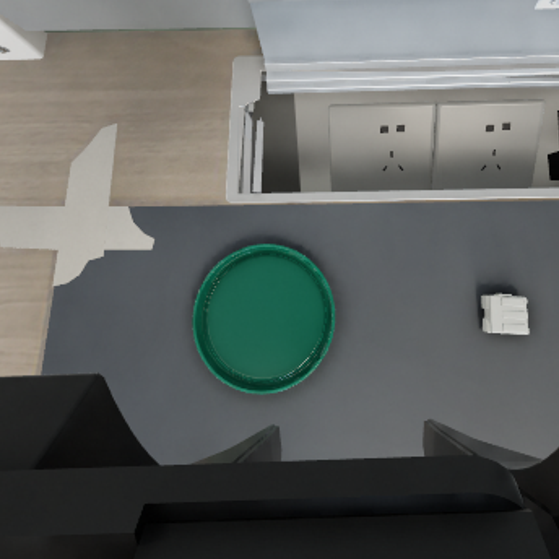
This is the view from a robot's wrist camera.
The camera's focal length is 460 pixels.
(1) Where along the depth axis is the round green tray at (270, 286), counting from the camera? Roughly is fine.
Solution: approx. 32 centimetres
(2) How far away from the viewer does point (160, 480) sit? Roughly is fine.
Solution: approx. 4 centimetres
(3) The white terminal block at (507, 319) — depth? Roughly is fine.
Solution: approx. 29 centimetres
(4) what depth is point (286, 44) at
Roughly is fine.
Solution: approx. 30 centimetres
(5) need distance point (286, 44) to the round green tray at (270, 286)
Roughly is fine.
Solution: approx. 17 centimetres
